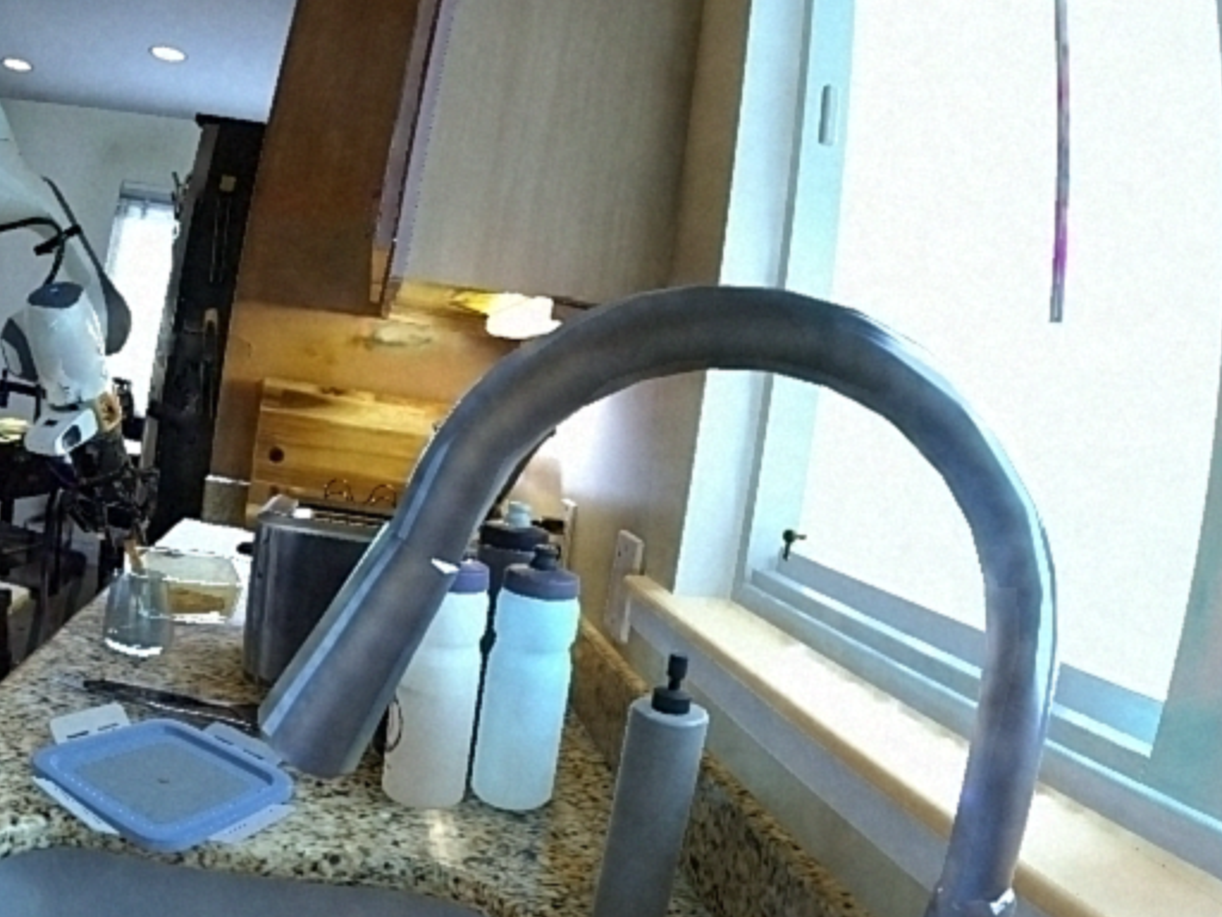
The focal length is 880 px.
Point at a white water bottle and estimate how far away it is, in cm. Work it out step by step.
Location: (528, 595)
Edge pixels: (487, 670), (568, 683)
Size in pixels = sqrt((568 - 487)^2 + (683 - 670)^2) = 82 px
Actual size: about 7.0 cm
Distance from the camera = focal length * actual size / size in pixels = 880 * 7.0 / 82 = 75.1 cm
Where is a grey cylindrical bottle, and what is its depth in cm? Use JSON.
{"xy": [659, 801], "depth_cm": 51.4}
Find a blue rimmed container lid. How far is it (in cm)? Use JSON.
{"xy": [103, 791], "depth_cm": 56.6}
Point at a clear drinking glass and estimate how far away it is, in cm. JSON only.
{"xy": [144, 631], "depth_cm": 86.7}
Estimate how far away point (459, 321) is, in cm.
176.5
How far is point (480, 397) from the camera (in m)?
0.245
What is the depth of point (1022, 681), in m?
0.235
